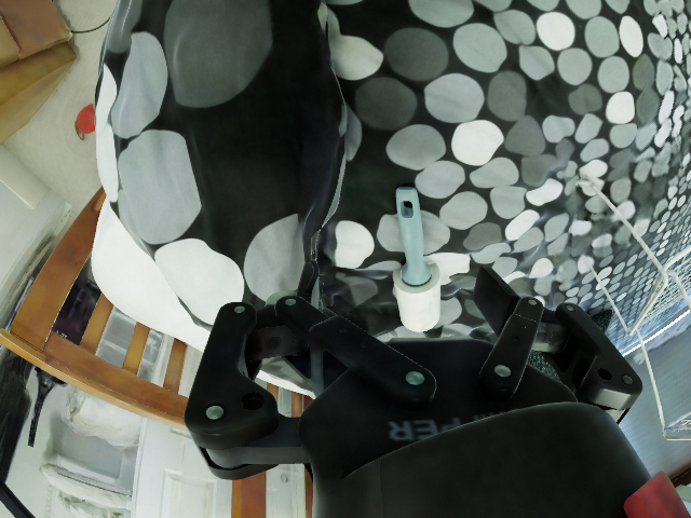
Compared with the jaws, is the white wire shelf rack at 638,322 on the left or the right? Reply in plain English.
In the photo, the white wire shelf rack at 638,322 is found to the right of the gripper.
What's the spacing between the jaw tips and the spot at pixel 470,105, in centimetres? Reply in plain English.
The distance separating the spot at pixel 470,105 from the fingertips is 18 centimetres.
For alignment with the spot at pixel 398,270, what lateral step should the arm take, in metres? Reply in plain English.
Measured left/right from the fingertips, the spot at pixel 398,270 sits 0.04 metres to the right.
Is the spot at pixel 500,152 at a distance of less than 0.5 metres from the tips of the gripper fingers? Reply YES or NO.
YES
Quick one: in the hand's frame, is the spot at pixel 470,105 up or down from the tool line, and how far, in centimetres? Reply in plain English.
The TCP, moving up or down in the gripper's frame to center on the spot at pixel 470,105, needs to go 11 centimetres up.
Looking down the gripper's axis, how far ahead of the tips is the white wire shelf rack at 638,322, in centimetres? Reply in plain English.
For the fingertips to be even with the white wire shelf rack at 638,322, the arm must advance 8 centimetres.
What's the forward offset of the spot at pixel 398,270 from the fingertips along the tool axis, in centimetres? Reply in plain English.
The approach depth from the fingertips to the spot at pixel 398,270 is about 21 centimetres.
